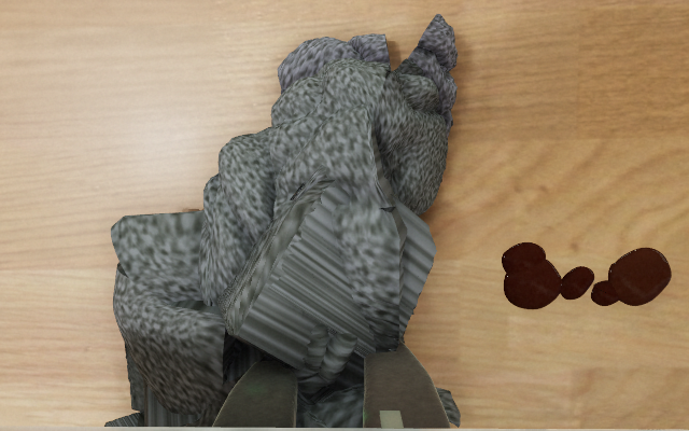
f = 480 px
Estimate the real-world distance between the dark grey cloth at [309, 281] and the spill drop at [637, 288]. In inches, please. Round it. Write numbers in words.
Six inches.
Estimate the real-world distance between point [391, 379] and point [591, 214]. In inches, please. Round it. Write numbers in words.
Five inches.
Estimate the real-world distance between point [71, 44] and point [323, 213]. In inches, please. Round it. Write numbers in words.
Five inches.
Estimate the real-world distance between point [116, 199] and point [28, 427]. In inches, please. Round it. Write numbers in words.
Four inches.
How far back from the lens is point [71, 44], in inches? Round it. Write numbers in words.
Eight inches.
